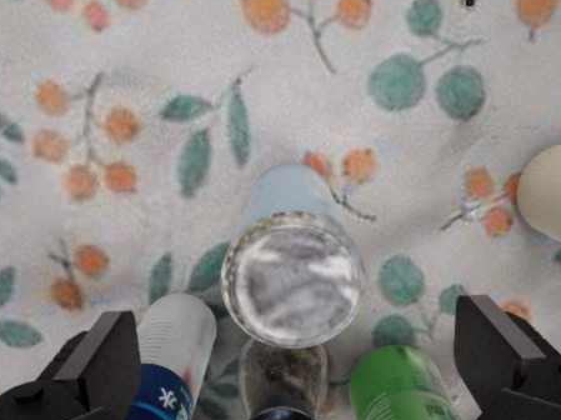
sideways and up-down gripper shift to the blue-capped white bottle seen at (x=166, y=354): Left: 0.063 m and down: 0.070 m.
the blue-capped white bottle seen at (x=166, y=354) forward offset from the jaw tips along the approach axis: 0.116 m.
